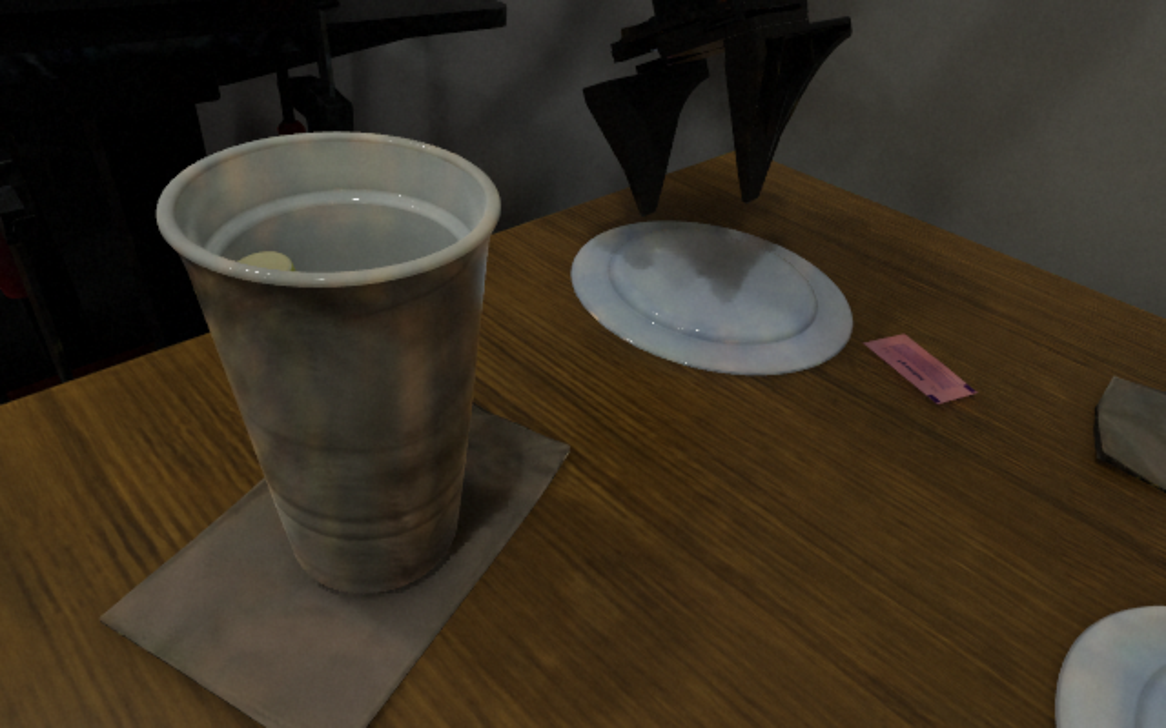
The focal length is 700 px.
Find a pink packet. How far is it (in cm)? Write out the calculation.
Pixel: (900, 350)
Opposite edges: (884, 338), (957, 398)
Apparent size = √((957 − 884)² + (398 − 338)²) = 94 px
Physical size ≈ 5.8 cm
Distance from the camera = focal length × physical size / apparent size = 700 × 5.8 / 94 = 43.2 cm
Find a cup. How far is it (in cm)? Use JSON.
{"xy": [359, 350], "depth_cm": 18.0}
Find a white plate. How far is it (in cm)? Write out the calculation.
Pixel: (707, 277)
Opposite edges: (572, 270), (852, 326)
Apparent size = √((852 − 572)² + (326 − 270)²) = 286 px
Physical size ≈ 18.5 cm
Distance from the camera = focal length × physical size / apparent size = 700 × 18.5 / 286 = 45.3 cm
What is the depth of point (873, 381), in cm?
40.8
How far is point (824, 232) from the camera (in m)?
0.563
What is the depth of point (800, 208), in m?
0.595
